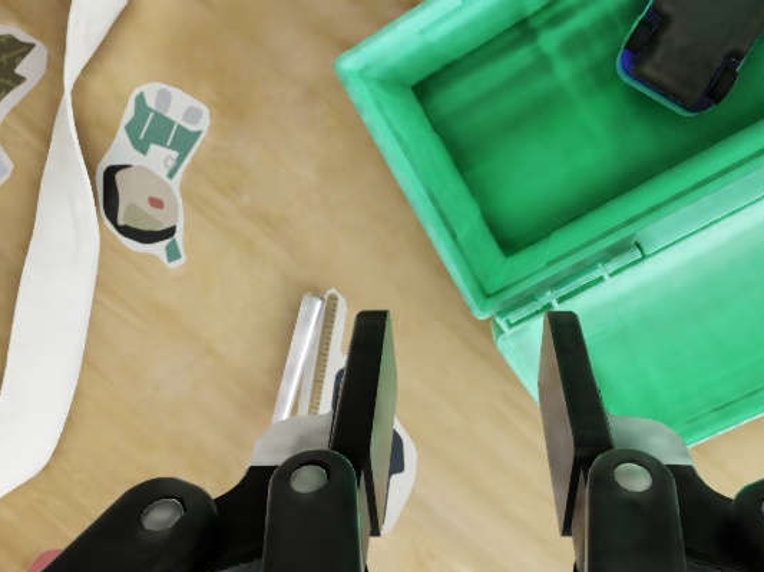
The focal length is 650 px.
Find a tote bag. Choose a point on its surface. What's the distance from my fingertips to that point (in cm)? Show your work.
Where the fingertips would meet: pixel (468, 346), depth ≈ 13.4 cm
Tote bag: pixel (70, 271), depth ≈ 24.5 cm
Forward = object depth - fingertip depth = 24.5 - 13.4 = 11.1 cm
Right of the fingertips ≈ -14.7 cm
Down from the fingertips ≈ -1.8 cm
Straight-line distance = sqrt(forward^2 + right^2 + down^2) = sqrt(11.1^2 + (-14.7)^2 + (-1.8)^2) = 18.5 cm
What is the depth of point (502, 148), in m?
0.217
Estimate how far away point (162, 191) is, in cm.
23.9
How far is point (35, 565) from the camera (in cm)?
27.9
